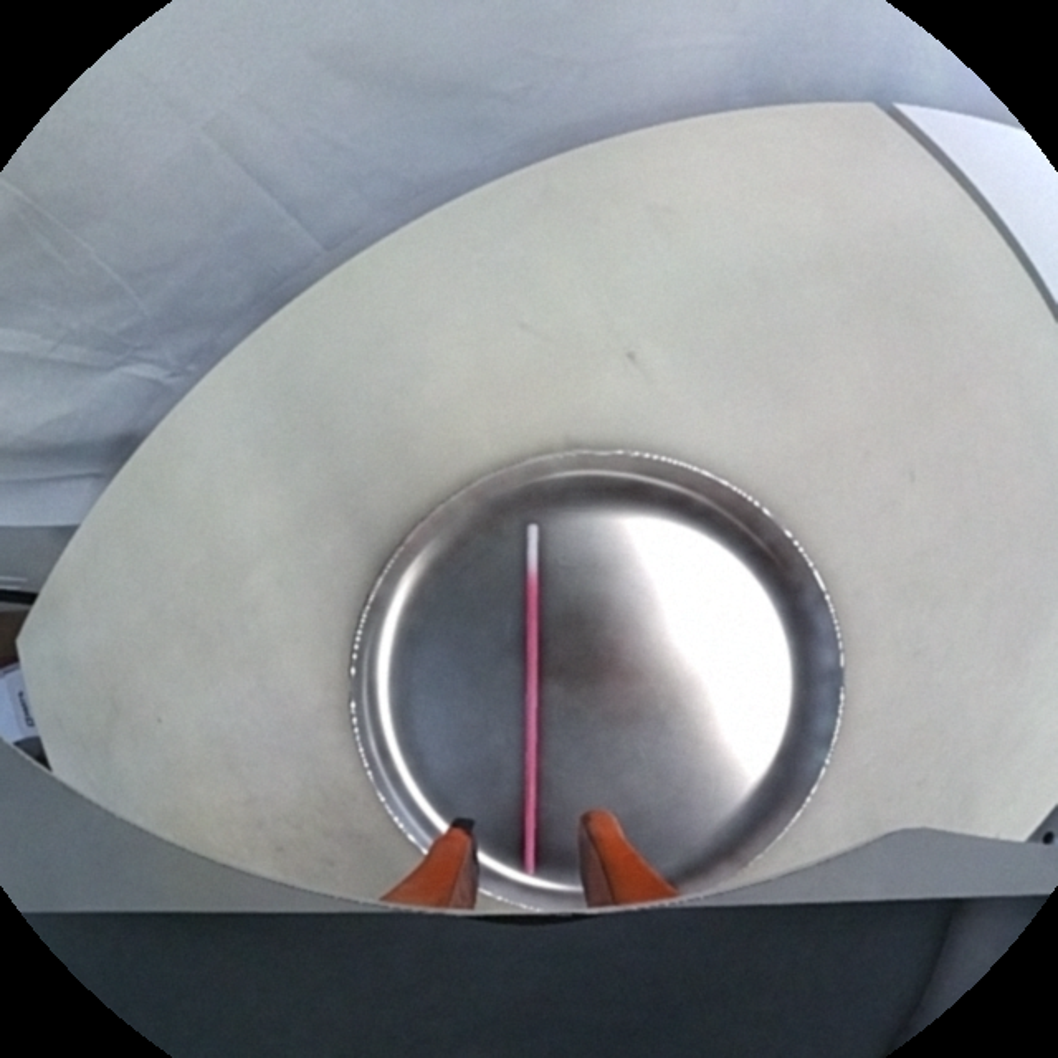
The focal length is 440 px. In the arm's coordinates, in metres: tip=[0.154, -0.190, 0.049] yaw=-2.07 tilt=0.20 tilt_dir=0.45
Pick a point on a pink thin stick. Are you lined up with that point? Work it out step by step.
Pink thin stick: pixel (533, 691)
Going straight down, the gripper lands at: (560, 727)
Gap right in the image: about -0.012 m
Gap up in the image: about 0.021 m
Image right, in the arm's axes = (cos(yaw), sin(yaw)) = (cos(-2.07), sin(-2.07)) = (-0.479, -0.878)
Image up, in the arm's axes = (-sin(yaw), cos(yaw)) = (0.878, -0.479)
Move = gap right * image right + gap up * image up = -0.012 * (-0.479, -0.878) + 0.021 * (0.878, -0.479) = (0.024, 0.000) m
New position = tip + move = (0.154, -0.190) + (0.024, 0.000) = (0.178, -0.190) m
Distance to move = sqrt(0.024^2 + 0.000^2) = 0.024 m
Lined up (within 0.02 m)? 0.024 >= 0.02, so no
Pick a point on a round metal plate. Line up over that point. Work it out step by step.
Round metal plate: pixel (698, 643)
Going straight down, the gripper lands at: (560, 727)
Gap right in the image: about 0.069 m
Gap up in the image: about 0.043 m
Image right, in the arm's axes = (cos(yaw), sin(yaw)) = (cos(-2.07), sin(-2.07)) = (-0.479, -0.878)
Image up, in the arm's axes = (-sin(yaw), cos(yaw)) = (0.878, -0.479)
Move = gap right * image right + gap up * image up = 0.069 * (-0.479, -0.878) + 0.043 * (0.878, -0.479) = (0.005, -0.081) m
New position = tip + move = (0.154, -0.190) + (0.005, -0.081) = (0.159, -0.271) m
Distance to move = sqrt(0.005^2 + (-0.081)^2) = 0.081 m
Lined up before moving (within 0.02 m)? 0.081 >= 0.02, so no
